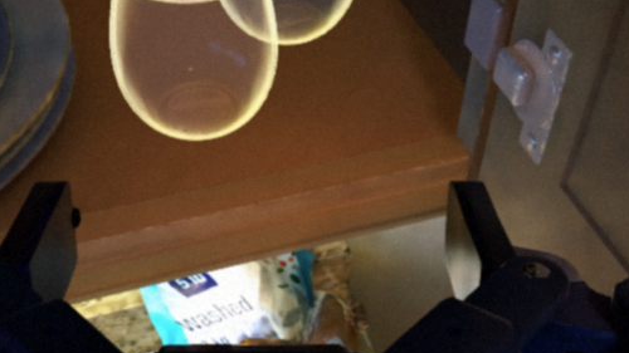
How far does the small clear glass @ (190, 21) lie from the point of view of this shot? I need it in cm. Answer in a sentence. The camera is 37.5 cm from the small clear glass @ (190, 21).
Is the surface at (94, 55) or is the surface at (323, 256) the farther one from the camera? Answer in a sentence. That's the surface at (323, 256).
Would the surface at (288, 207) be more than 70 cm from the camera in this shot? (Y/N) N
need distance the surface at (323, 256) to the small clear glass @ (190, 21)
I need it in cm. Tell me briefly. About 57.5 cm.
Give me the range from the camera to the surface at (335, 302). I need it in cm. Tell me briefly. Close to 90.0 cm.
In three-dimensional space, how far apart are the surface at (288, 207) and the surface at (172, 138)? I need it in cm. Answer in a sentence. It comes to 7.3 cm.
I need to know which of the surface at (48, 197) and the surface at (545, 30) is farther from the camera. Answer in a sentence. I'd go with the surface at (545, 30).
